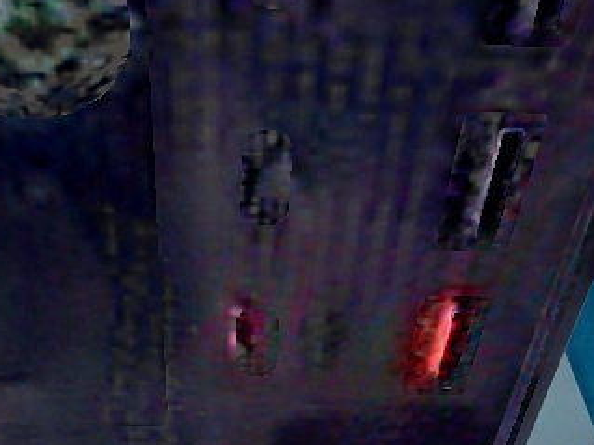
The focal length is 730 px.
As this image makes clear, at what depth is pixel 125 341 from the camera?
2.77 inches

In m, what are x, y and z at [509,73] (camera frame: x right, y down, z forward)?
(0.015, -0.011, 0.054)

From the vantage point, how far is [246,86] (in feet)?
0.175

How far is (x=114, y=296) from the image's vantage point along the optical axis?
66 millimetres

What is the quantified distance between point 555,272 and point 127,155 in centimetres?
3.9

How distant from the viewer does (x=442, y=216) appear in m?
0.062

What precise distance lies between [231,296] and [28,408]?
0.088 feet

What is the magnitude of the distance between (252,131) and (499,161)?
0.77 inches

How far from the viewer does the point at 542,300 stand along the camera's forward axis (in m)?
0.069

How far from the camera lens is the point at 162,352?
0.235 ft

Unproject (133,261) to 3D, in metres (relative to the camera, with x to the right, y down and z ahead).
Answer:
(-0.015, 0.003, 0.064)

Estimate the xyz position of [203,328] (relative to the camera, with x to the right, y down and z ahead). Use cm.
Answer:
(-0.9, 1.0, 7.0)

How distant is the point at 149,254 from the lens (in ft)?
0.208

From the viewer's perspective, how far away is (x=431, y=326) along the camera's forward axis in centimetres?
7.1

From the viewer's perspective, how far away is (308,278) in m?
0.066
